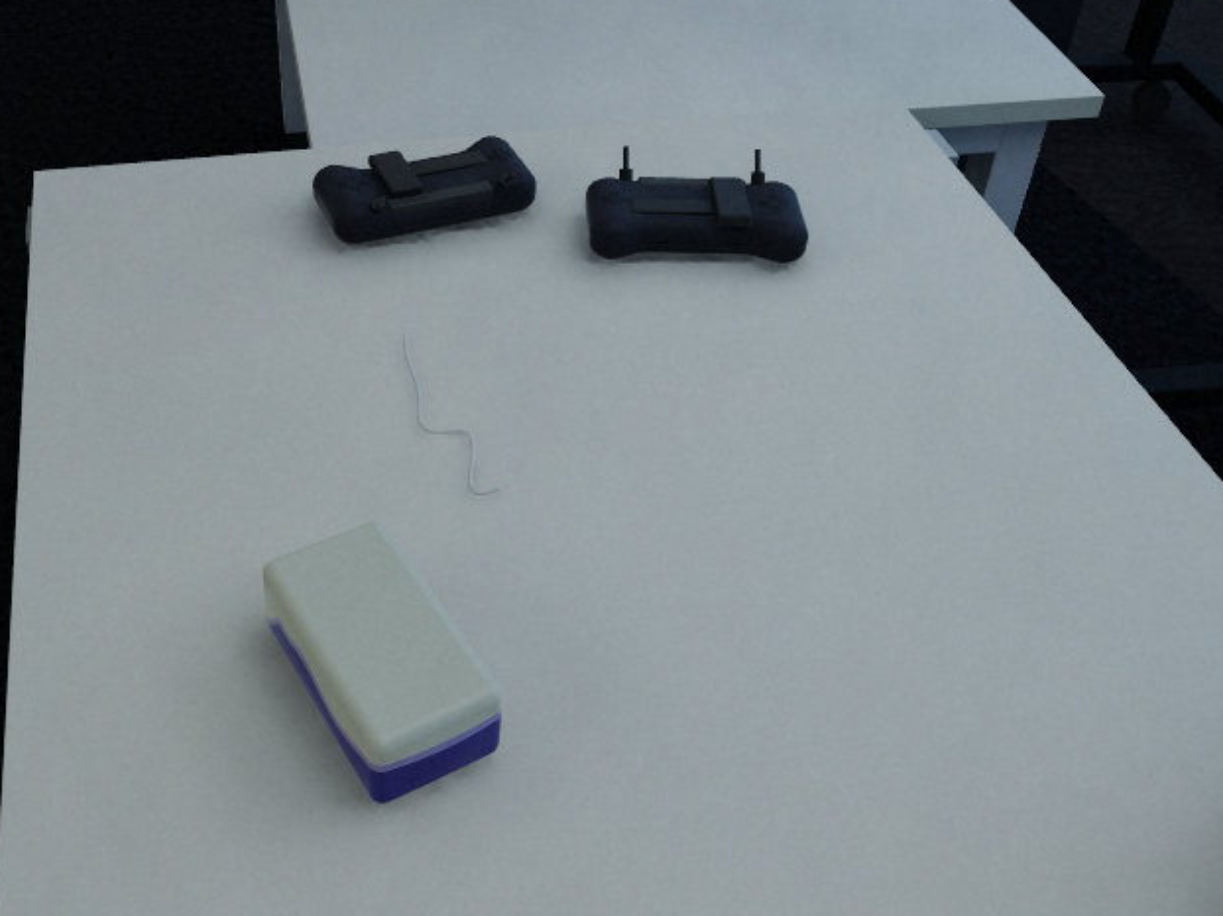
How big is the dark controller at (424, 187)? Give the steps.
Physical size: about 17.4 cm
Edges: (320, 208), (526, 167)
Size in pixels = sqrt((526 - 320)^2 + (208 - 167)^2) = 210 px
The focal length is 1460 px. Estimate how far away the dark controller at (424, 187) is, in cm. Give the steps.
Depth = focal length * physical size / size in pixels = 1460 * 17.4 / 210 = 121.0 cm
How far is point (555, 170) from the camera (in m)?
1.281
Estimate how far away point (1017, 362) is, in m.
1.096
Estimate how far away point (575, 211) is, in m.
1.232
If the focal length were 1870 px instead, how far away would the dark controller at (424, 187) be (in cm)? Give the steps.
Depth = focal length * physical size / size in pixels = 1870 * 17.4 / 210 = 154.9 cm
